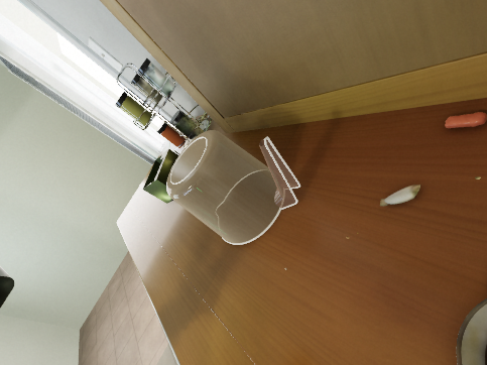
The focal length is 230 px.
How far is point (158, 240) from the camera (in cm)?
52.5
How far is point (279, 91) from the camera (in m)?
0.326
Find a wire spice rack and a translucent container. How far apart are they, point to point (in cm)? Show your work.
Wire spice rack: pixel (201, 125), depth ≈ 70.6 cm
Translucent container: pixel (242, 187), depth ≈ 26.8 cm
Offset in the image plane ≈ 22.4 cm
Depth offset = 70.6 - 26.8 = 43.8 cm
Total distance = √(offset in the image plane² + depth offset²) = √(22.4² + 43.8²) = 49.2 cm
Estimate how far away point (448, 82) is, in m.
0.197
